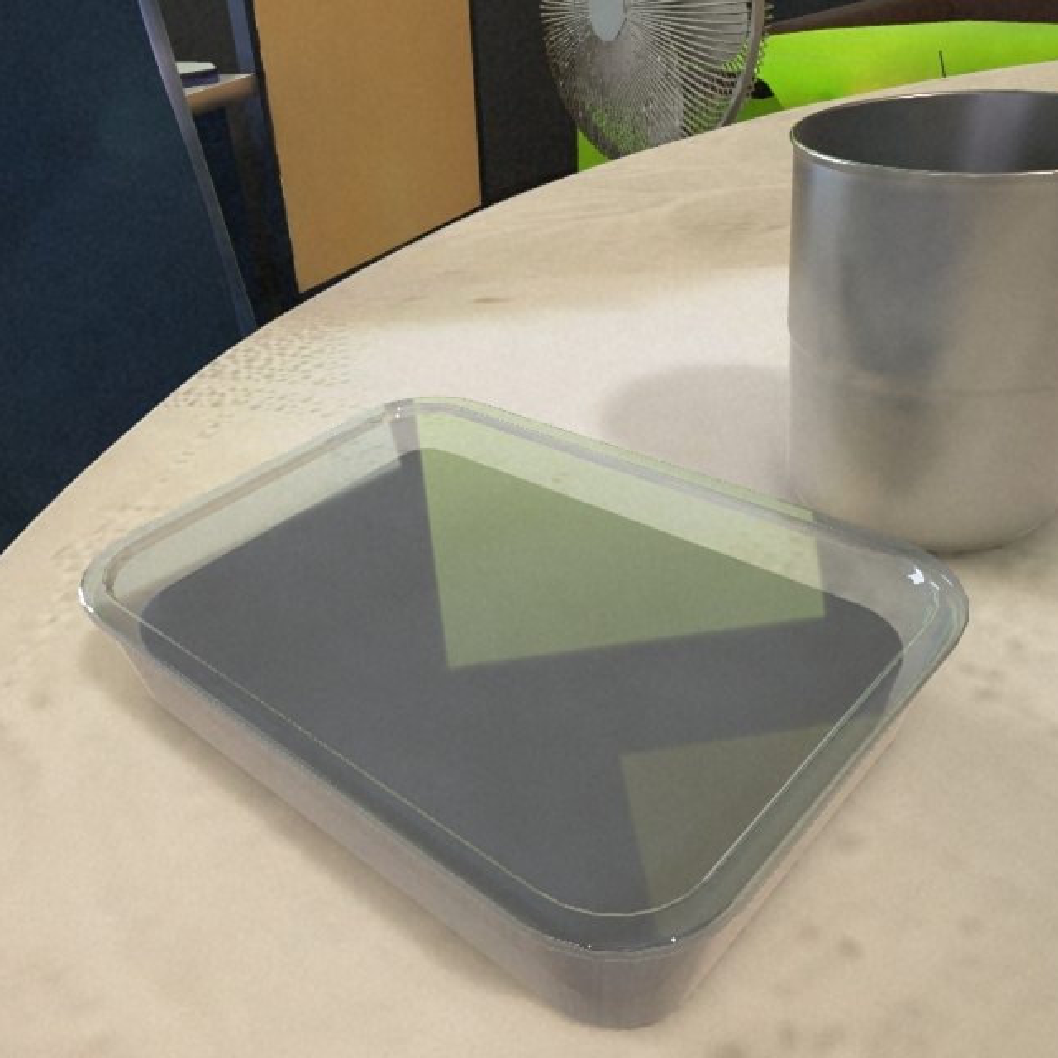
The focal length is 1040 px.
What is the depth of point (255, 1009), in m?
0.149
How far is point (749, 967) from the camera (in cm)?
14.8
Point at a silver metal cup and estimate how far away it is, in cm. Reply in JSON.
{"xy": [964, 230], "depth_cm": 18.3}
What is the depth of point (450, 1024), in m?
0.145
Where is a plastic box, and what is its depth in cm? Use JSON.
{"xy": [673, 655], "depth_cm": 16.6}
